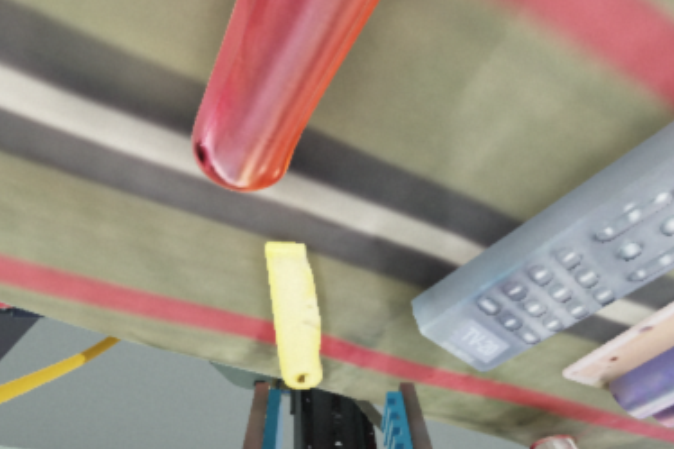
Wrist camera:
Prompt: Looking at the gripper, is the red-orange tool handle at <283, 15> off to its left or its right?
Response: left

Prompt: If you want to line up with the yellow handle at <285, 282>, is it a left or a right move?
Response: left

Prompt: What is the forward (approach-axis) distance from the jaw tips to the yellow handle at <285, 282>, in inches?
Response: 1.7

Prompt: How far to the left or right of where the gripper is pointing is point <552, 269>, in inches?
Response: right by 2.7

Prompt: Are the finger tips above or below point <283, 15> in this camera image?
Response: below

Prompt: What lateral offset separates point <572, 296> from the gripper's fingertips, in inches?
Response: right by 3.1

